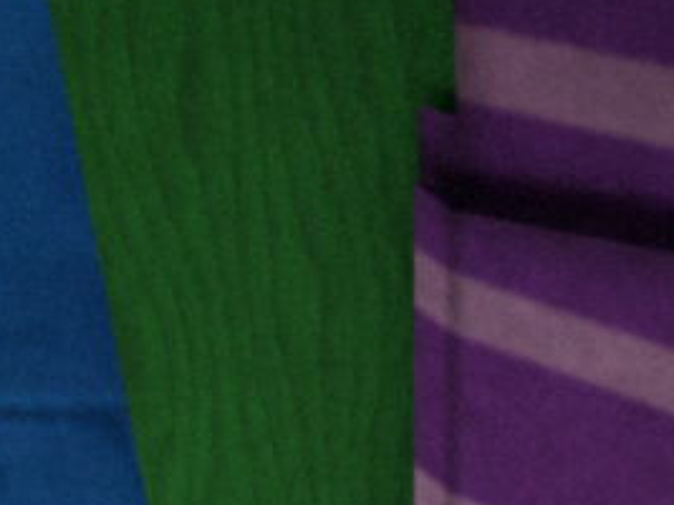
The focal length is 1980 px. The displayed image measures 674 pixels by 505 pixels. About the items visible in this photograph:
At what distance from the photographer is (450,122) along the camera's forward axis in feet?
0.64

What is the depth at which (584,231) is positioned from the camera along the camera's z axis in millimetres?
182

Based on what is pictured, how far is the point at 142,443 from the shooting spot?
0.25 metres

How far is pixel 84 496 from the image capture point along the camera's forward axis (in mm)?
407

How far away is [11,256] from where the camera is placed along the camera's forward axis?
38.9 cm

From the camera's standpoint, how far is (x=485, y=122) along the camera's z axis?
18.9 centimetres

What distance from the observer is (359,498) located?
22.8 centimetres

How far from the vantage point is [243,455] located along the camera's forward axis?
0.24 meters
